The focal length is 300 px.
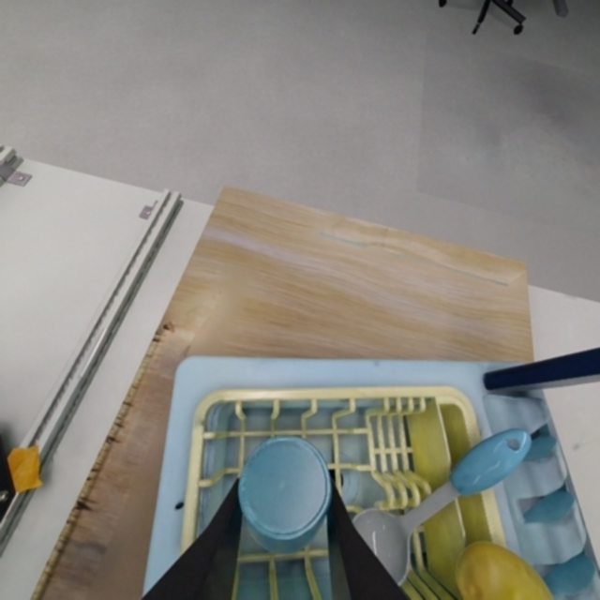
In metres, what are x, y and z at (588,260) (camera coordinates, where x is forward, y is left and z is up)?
(1.407, -1.365, 0.189)

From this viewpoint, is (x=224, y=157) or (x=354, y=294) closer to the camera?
(x=354, y=294)

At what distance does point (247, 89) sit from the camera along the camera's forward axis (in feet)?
5.27

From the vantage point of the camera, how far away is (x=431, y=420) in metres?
0.21

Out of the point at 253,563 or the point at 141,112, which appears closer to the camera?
the point at 253,563

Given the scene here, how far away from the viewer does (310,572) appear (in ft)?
0.65

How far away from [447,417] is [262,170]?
1.39 metres

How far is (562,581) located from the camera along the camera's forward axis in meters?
0.17

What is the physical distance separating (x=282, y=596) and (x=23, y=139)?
6.119 ft

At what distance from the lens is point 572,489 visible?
19.8 cm

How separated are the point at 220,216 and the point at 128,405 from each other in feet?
0.73

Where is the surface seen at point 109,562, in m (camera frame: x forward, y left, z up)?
(0.223, 0.143, -0.197)

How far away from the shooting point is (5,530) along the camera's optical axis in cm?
22.6

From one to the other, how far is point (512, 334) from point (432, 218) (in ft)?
3.93

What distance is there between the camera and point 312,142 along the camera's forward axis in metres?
1.50

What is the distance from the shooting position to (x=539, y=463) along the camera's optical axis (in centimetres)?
18.4

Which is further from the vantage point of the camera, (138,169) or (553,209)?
(553,209)
